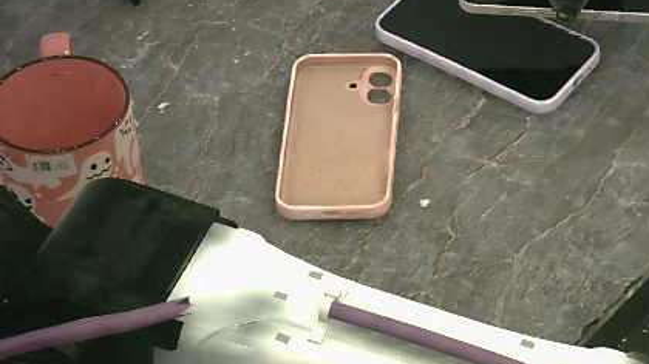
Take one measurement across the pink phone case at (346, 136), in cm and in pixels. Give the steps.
Real span: about 7.7 cm
Edges: (283, 131), (397, 141)
Span in the image = sqrt((397 - 283)^2 + (141 - 131)^2) = 114 px
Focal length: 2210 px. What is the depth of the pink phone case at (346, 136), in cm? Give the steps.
Depth = focal length * real span / span in the image = 2210 * 7.7 / 114 = 149.3 cm
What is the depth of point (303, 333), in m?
0.828
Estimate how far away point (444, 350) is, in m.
0.820
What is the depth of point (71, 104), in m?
1.396
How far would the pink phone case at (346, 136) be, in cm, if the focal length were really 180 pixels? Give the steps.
Depth = focal length * real span / span in the image = 180 * 7.7 / 114 = 12.2 cm
